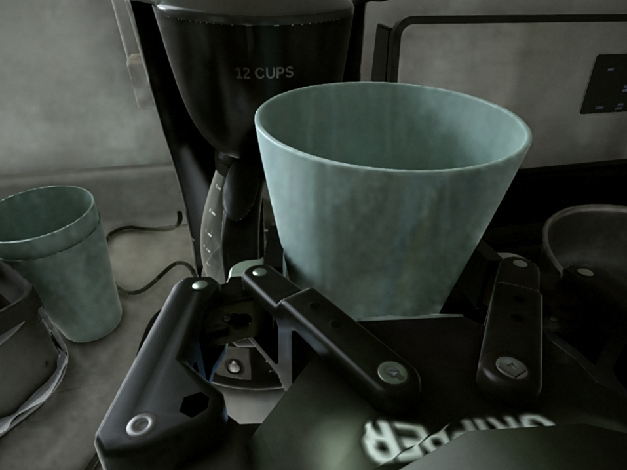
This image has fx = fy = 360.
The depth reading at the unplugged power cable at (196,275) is 369 millimetres.
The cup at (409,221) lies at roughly 96 millimetres from the camera.
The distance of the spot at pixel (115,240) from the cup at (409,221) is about 517 millimetres.
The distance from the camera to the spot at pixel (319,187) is 97 millimetres.
